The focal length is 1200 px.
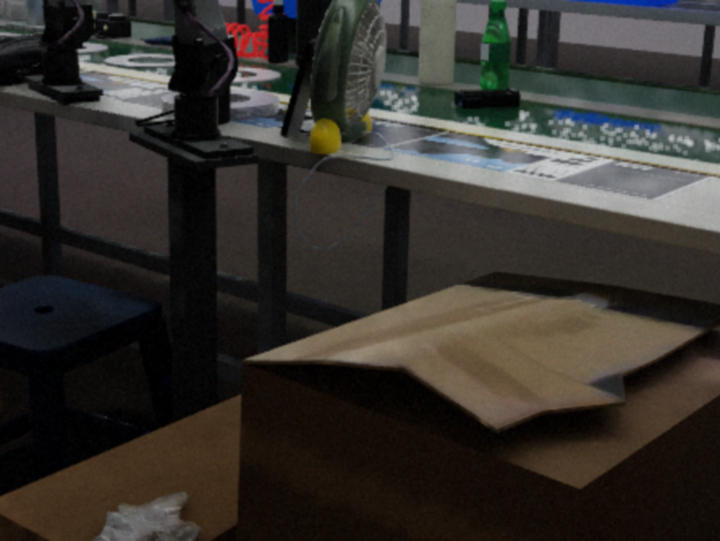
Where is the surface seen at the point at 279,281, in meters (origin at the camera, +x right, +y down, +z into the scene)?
(-0.153, 0.020, 2.278)

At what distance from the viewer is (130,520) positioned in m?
1.390

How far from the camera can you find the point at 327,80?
1696 millimetres

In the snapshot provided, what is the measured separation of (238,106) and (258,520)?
0.854 meters

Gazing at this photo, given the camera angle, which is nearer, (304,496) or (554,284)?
(304,496)

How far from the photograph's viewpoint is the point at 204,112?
170.2 cm

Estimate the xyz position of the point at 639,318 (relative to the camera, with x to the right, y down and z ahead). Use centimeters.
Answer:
(33.7, 5.7, 144.8)

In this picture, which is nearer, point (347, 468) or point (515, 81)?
point (347, 468)

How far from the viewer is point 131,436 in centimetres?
212.4

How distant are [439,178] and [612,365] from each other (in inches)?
17.58

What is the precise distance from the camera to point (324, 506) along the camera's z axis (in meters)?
1.265

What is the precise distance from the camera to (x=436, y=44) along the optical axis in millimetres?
2358

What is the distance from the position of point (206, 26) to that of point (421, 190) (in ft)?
1.233

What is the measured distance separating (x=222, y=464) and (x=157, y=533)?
221 millimetres

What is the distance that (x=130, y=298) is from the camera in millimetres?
2002

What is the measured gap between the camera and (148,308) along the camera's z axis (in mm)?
1958

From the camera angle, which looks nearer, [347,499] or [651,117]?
[347,499]
